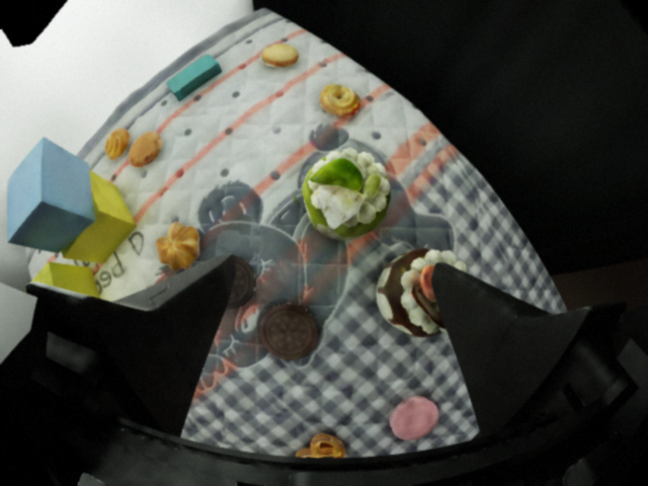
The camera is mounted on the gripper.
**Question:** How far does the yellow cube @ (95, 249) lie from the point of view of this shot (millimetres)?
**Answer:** Around 186 mm

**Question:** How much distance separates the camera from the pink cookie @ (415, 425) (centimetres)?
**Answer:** Around 19.0 cm

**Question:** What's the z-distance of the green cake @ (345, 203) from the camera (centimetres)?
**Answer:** Around 17.0 cm

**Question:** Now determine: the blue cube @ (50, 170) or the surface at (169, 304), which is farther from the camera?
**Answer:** The blue cube @ (50, 170)

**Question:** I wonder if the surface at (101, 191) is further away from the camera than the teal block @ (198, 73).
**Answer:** No

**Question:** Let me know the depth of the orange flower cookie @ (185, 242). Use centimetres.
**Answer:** Around 20.7 cm

